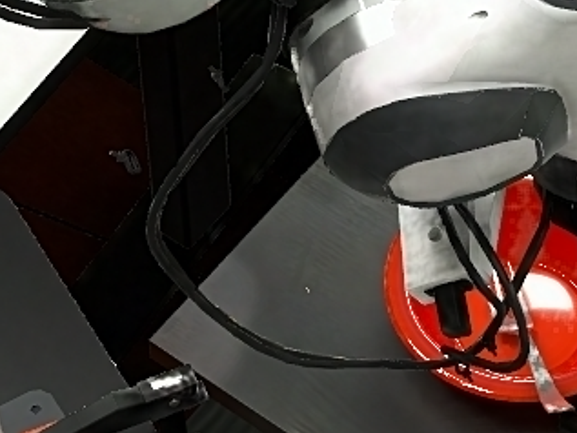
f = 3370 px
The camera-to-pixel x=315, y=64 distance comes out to 1.5 m.
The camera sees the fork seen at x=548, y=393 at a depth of 2.1 m.
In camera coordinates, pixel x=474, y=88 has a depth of 1.5 m.
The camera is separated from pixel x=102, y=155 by 3.2 m.
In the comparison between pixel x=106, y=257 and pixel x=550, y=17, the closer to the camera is pixel x=550, y=17.
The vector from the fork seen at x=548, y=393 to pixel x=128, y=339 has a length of 1.0 m.
